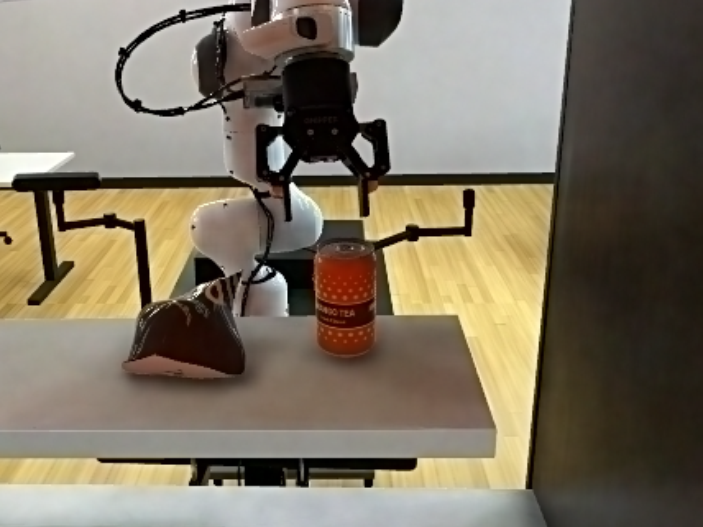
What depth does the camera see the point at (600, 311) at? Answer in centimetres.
105

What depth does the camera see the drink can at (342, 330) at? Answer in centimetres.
73

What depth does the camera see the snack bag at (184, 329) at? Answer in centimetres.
72

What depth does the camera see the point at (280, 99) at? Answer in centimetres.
90

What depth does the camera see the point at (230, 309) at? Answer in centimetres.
77

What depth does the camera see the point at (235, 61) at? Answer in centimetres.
125

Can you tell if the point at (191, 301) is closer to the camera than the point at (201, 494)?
Yes.

